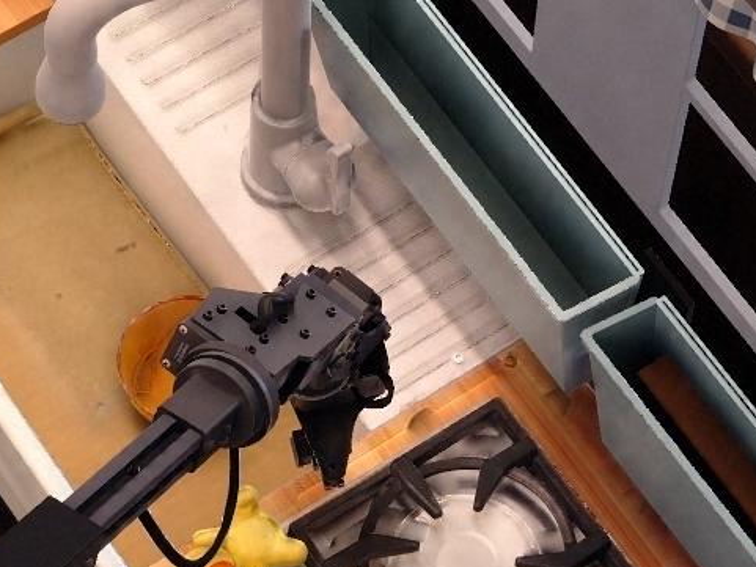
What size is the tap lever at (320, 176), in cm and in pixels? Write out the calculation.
Physical size ≈ 3.9 cm
Edges: (315, 211), (326, 139)
Apparent size = √((326 - 315)² + (211 - 139)²) = 73 px
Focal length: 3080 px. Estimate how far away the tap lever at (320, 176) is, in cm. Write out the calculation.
Distance from the camera = focal length × physical size / apparent size = 3080 × 3.9 / 73 = 164.5 cm
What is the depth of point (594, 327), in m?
1.50
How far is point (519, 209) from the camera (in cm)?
161.0
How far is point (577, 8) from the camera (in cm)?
140.7
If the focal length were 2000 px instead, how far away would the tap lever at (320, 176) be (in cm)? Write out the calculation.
Distance from the camera = focal length × physical size / apparent size = 2000 × 3.9 / 73 = 106.8 cm
